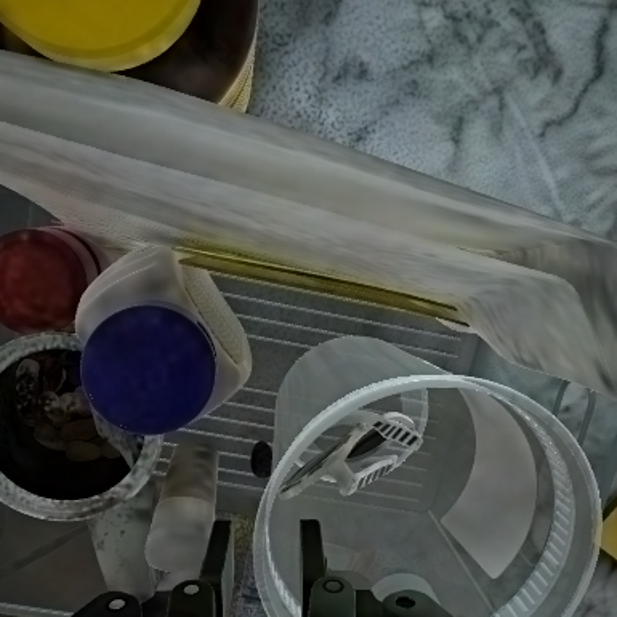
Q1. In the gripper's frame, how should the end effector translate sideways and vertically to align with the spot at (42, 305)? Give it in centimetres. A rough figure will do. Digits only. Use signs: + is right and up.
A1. (-9, 8)

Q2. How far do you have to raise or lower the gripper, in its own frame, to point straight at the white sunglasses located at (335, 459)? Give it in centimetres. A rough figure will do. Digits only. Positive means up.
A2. 2

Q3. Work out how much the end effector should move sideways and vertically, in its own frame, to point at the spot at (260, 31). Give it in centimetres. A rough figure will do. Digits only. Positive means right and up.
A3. (-1, 20)

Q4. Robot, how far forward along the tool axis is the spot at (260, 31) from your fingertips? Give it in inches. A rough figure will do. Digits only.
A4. 5

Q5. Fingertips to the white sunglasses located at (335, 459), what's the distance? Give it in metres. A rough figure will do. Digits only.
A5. 0.04

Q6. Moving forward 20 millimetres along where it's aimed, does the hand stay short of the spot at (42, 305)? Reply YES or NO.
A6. YES.

